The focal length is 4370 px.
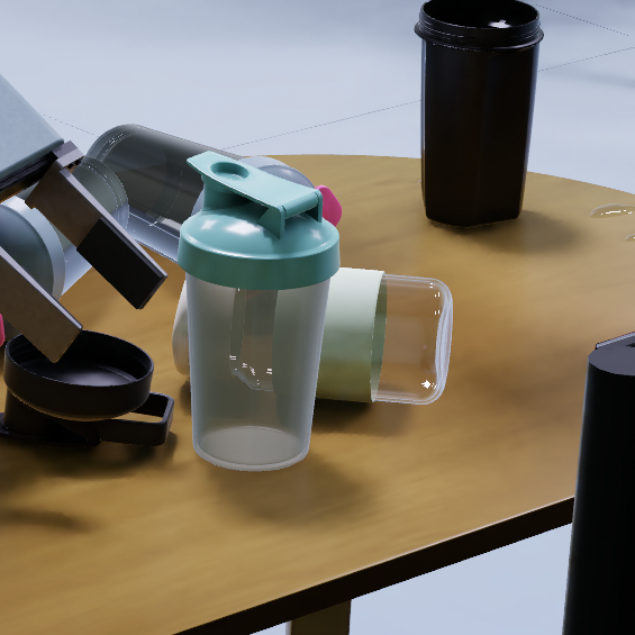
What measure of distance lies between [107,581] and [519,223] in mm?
672

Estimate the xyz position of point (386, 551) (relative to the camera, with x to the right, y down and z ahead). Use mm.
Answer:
(39, 132, 2459)

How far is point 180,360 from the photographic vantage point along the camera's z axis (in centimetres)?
265.0

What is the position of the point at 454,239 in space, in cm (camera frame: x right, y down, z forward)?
(9.2, -5.2, 295.1)

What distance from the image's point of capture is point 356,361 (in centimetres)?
262.3

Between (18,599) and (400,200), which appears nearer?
(18,599)

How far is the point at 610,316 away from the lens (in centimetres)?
282.7

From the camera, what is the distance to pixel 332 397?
2651 mm

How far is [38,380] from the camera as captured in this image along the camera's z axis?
8.346ft

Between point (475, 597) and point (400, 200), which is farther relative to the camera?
point (475, 597)

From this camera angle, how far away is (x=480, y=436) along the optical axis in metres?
2.625

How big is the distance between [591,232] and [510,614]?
912 mm

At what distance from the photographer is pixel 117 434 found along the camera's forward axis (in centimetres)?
256.6

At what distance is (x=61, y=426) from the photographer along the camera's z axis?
259.0 cm

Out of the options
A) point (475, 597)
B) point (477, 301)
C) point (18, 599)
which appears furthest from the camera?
point (475, 597)

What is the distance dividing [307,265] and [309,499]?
0.136m

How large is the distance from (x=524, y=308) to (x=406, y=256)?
4.58 inches

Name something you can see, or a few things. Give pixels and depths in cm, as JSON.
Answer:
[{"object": "black shaker bottle", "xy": [491, 111], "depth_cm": 294.5}, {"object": "translucent shaker cup", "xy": [269, 387], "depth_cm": 253.3}, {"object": "black shaker lid", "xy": [45, 409], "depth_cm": 255.0}]
